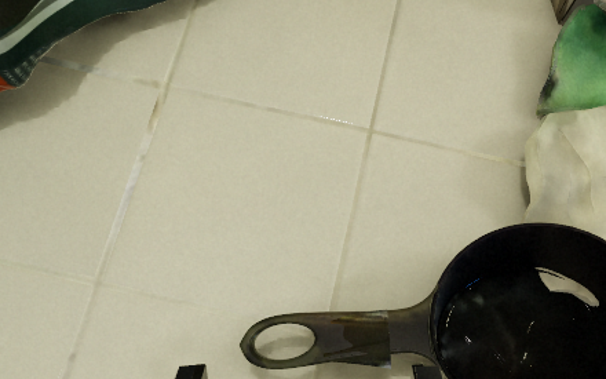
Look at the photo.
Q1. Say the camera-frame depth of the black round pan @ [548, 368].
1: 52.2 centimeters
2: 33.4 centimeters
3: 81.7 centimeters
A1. 2

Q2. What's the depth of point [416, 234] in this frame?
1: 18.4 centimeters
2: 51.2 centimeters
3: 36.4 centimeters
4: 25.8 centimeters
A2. 3

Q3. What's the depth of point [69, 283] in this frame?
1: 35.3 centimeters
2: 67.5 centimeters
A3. 1

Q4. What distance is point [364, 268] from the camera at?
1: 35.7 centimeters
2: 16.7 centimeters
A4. 1

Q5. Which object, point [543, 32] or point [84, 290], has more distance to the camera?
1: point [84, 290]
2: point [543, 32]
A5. 2

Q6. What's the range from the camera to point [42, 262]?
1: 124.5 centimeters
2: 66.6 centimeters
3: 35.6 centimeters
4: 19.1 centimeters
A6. 3

